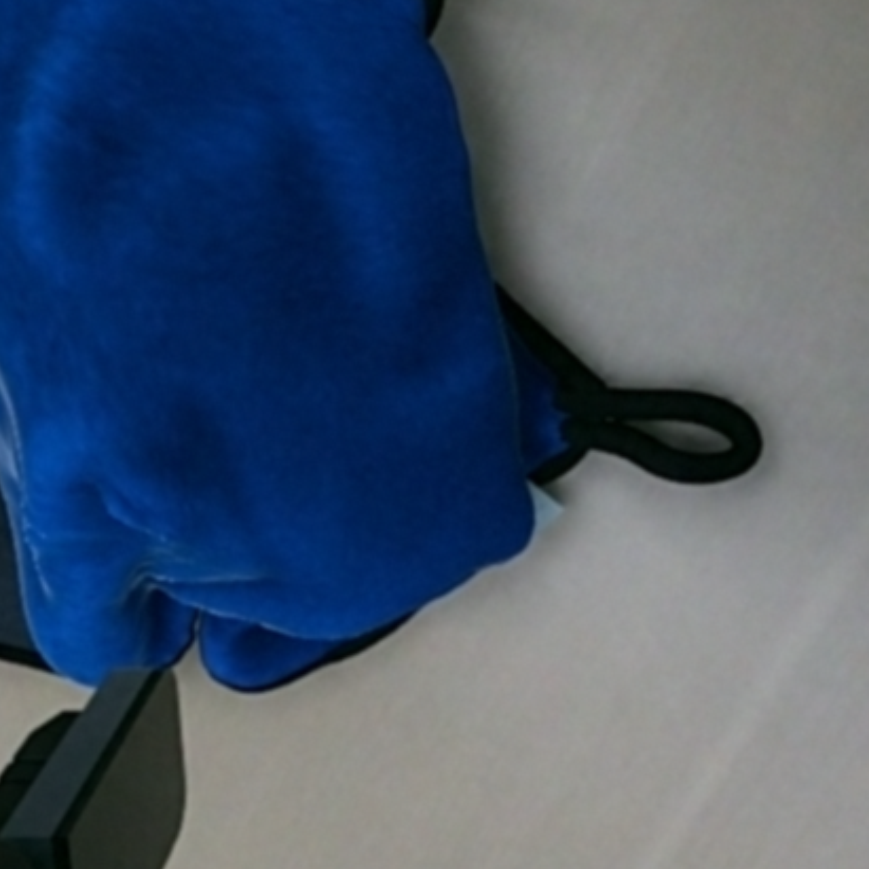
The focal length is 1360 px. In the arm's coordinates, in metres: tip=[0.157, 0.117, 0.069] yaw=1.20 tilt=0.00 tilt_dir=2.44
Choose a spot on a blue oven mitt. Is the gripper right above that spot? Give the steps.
Blue oven mitt: at (146, 430)
Spot straight below the gripper: (541, 398)
Gap right in the picture ≈ -0.071 m
Gap up in the picture ≈ 0.012 m (as if seen from straight overhead; perspective puts the point's pixel below the landing spot)
Picture right, in the arm's axes = (cos(yaw), sin(yaw)) = (cos(1.20), sin(1.20)) = (0.362, 0.932)
Picture up, in the arm's axes = (-sin(yaw), cos(yaw)) = (-0.932, 0.362)
Move = gap right × picture right + gap up × picture up = -0.071 × (0.362, 0.932) + 0.012 × (-0.932, 0.362) = (-0.037, -0.062) m
Target = tip + move = (0.157, 0.117) + (-0.037, -0.062) = (0.120, 0.055) m
Length of the move = √((-0.037)² + (-0.062)²) = 0.072 m
Lined up (within 0.02 m)? 0.072 ≥ 0.02, so no
